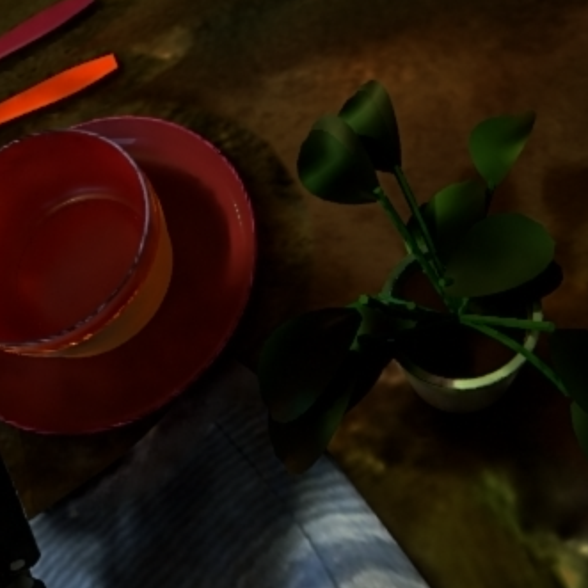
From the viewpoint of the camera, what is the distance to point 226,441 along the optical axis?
1.185 ft

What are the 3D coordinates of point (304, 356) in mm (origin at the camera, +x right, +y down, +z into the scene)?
(3, 19, 224)

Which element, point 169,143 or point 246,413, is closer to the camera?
point 246,413

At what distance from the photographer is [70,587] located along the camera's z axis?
1.163 feet

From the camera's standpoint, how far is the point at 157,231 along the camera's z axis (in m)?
0.359

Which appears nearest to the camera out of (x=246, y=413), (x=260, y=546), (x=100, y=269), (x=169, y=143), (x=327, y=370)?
(x=327, y=370)

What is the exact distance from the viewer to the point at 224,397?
373 millimetres

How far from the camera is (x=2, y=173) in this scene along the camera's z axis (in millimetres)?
395

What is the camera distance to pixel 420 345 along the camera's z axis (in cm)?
29.2

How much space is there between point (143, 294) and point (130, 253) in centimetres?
4.9

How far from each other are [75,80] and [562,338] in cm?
35.5

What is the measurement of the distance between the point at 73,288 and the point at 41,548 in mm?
135

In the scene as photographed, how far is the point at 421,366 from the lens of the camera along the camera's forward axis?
28.9cm

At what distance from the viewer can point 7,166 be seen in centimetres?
39.4

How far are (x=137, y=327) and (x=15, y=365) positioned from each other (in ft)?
0.264

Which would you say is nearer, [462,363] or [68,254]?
[462,363]

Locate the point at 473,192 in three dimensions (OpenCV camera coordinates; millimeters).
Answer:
(70, -39, 279)
